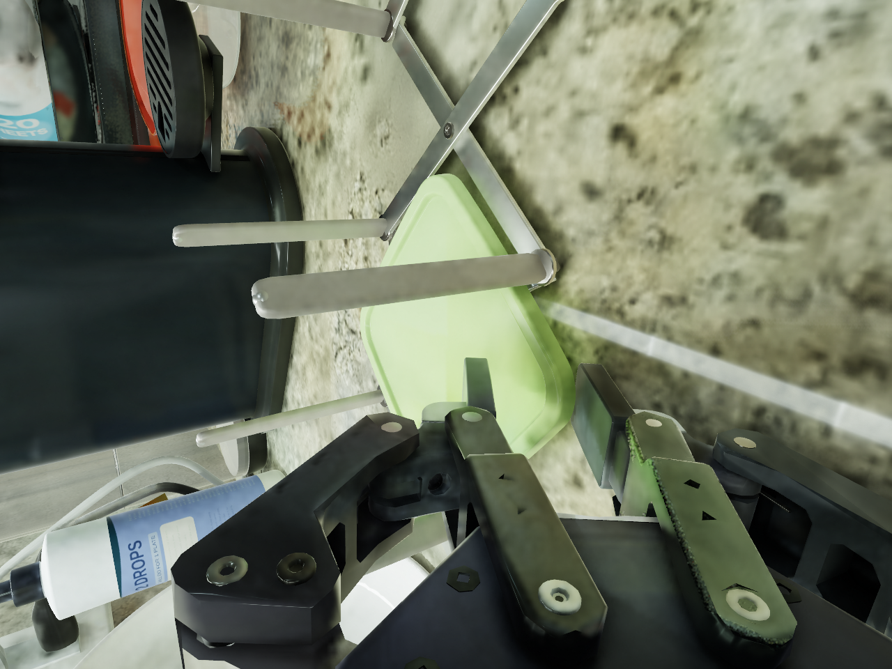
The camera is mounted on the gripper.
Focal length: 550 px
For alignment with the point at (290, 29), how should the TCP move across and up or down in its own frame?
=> left: 12.0cm, up: 13.6cm
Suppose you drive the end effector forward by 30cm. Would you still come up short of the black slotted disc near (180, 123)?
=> nope
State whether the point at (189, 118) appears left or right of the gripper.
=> left
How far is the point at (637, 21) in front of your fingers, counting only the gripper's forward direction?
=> about 0.7cm
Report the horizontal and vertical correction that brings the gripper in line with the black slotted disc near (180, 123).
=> left: 16.7cm, up: 8.1cm
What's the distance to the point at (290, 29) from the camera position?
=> about 33.4cm
